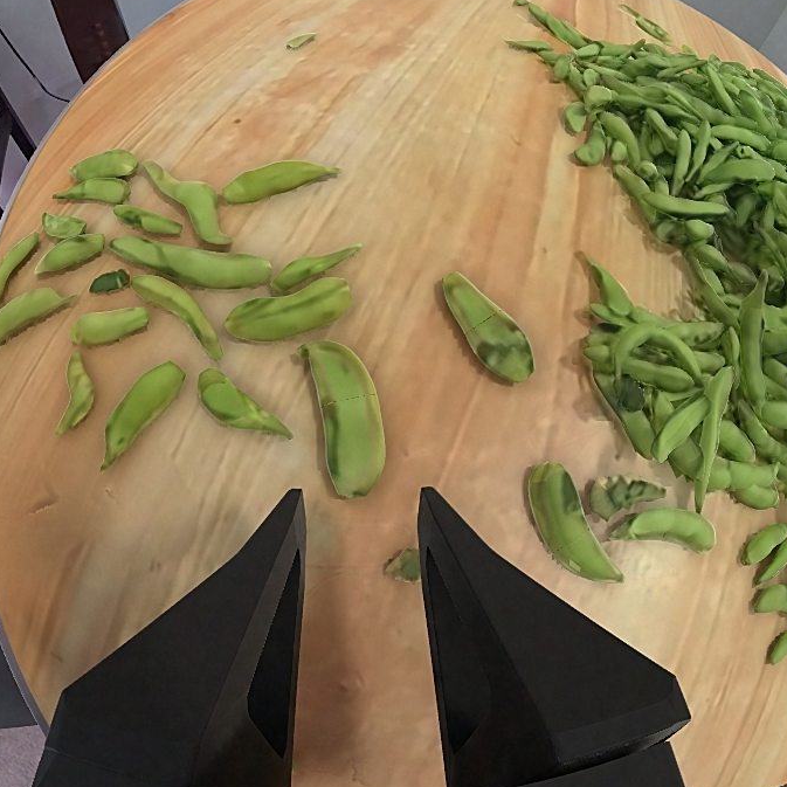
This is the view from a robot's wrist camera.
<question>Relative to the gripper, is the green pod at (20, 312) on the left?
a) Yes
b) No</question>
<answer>a</answer>
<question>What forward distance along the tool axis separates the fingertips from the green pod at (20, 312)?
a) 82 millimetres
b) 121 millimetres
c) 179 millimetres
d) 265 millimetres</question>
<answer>a</answer>
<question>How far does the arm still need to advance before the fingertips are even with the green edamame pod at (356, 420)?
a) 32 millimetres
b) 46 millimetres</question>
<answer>b</answer>
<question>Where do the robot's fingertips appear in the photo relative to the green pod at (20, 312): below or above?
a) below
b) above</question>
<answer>a</answer>
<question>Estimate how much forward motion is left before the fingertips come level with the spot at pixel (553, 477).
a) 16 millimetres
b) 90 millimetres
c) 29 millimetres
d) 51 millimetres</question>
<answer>c</answer>
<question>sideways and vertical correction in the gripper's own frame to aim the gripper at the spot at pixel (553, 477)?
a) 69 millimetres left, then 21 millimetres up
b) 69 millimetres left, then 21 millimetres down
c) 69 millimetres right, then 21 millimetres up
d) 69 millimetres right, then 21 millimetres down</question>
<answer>d</answer>
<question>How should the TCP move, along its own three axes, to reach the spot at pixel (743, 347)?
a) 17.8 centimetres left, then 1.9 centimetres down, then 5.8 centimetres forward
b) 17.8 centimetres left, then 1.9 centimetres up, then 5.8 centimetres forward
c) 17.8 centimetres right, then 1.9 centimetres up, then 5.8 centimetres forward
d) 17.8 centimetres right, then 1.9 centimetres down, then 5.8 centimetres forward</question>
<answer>c</answer>
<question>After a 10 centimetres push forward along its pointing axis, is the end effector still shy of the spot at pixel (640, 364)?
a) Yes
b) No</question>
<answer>b</answer>
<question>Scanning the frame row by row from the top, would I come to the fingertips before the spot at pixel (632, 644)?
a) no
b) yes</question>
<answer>b</answer>
